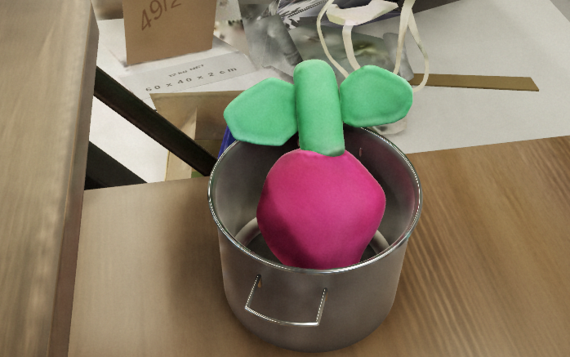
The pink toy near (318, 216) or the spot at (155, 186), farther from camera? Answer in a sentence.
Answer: Out of the pink toy near (318, 216) and the spot at (155, 186), the one further from the camera is the spot at (155, 186).
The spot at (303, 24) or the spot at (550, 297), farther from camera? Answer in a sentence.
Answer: Out of the spot at (303, 24) and the spot at (550, 297), the one further from the camera is the spot at (303, 24).
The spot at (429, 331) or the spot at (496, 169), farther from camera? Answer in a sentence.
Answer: Out of the spot at (429, 331) and the spot at (496, 169), the one further from the camera is the spot at (496, 169).
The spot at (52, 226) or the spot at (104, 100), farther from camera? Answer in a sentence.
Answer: Out of the spot at (52, 226) and the spot at (104, 100), the one further from the camera is the spot at (104, 100).
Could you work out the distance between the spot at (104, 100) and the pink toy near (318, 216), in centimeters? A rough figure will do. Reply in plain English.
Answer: Straight-line distance, the spot at (104, 100) to the pink toy near (318, 216): 13 centimetres.
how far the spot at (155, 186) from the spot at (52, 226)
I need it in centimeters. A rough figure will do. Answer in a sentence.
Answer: The distance of the spot at (155, 186) from the spot at (52, 226) is about 19 centimetres.
